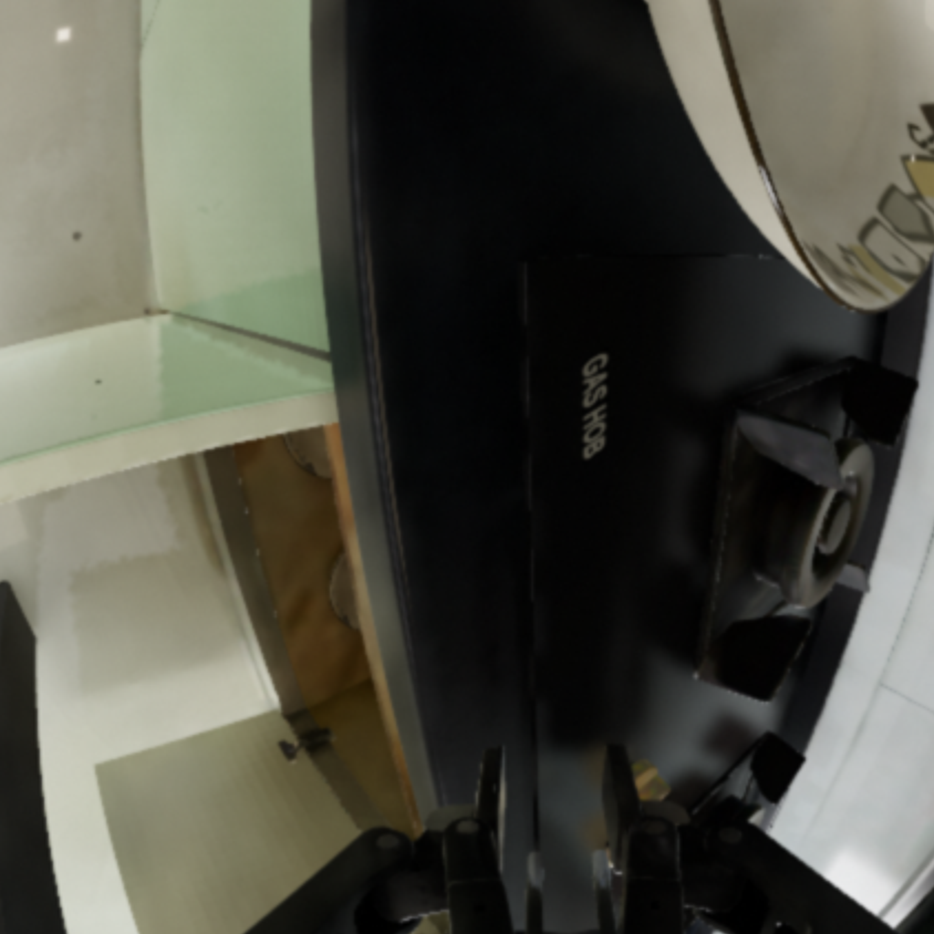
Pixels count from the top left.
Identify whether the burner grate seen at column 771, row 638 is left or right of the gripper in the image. Right.
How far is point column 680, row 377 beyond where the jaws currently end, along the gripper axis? 0.144 m.
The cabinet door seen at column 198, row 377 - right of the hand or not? No.
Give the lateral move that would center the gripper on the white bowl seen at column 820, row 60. 0.089 m to the right.
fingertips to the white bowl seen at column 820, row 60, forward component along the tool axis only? 0.013 m.
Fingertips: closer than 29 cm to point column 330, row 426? No.
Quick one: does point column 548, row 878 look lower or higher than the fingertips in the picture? Lower.
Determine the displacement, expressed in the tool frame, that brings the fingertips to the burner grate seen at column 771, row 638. 0.163 m to the right / 0.047 m down / 0.219 m forward.
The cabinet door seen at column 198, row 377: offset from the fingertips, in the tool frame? 0.169 m to the left / 0.130 m up / 0.109 m forward.
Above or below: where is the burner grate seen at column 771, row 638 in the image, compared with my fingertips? Above.
